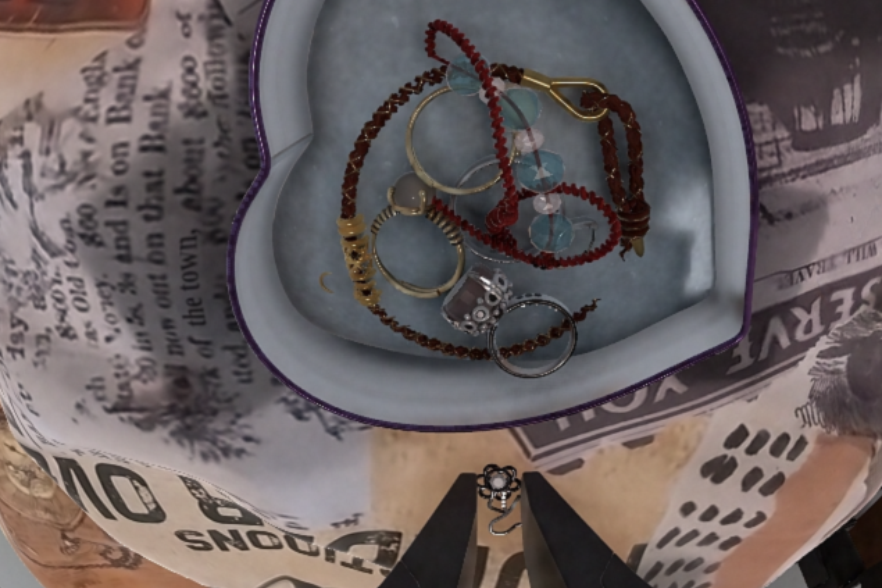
[INFO] gripper-frame vertical shift to the purple heart-shaped box at (371, 392): 23 mm up
[INFO] the purple heart-shaped box at (371, 392) lateral offset from the gripper axis: 30 mm left
[INFO] the purple heart-shaped box at (371, 392) approach depth from the gripper tips: 9 mm
